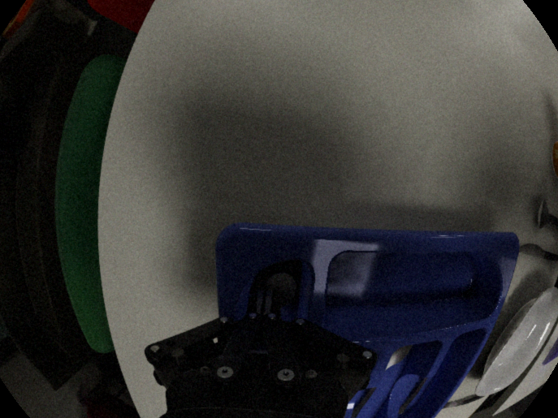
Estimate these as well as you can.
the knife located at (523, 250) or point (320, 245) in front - Point (320, 245).
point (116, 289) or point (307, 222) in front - Point (307, 222).
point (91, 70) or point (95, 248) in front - Point (91, 70).
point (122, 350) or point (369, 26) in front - Point (369, 26).
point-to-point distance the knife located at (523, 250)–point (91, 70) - 596 millimeters.
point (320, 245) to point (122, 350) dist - 338 millimeters.
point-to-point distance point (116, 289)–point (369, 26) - 405 millimeters.
